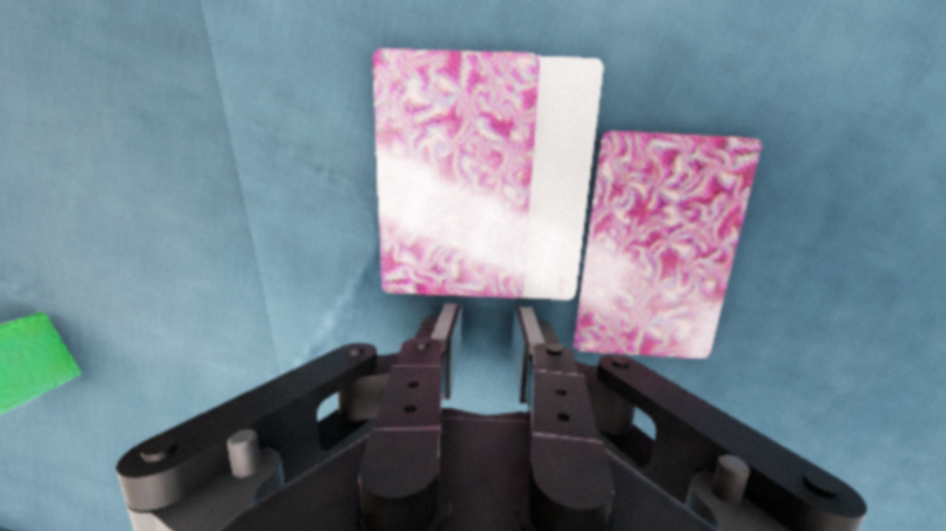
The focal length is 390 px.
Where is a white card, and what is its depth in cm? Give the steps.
Location: (571, 145)
Edges: (554, 298), (570, 58)
Size in the image = sqrt((570 - 554)^2 + (298 - 58)^2) = 241 px
Physical size: about 8.6 cm
Depth = focal length * physical size / size in the image = 390 * 8.6 / 241 = 13.9 cm
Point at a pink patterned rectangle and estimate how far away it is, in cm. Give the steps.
Location: (671, 181)
Edges: (652, 354), (682, 134)
Size in the image = sqrt((682 - 652)^2 + (354 - 134)^2) = 222 px
Physical size: about 8.6 cm
Depth = focal length * physical size / size in the image = 390 * 8.6 / 222 = 15.1 cm
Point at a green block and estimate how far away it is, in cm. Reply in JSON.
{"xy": [35, 359], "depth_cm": 15.9}
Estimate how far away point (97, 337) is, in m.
0.168
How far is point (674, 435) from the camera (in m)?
0.087
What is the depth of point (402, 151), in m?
0.139
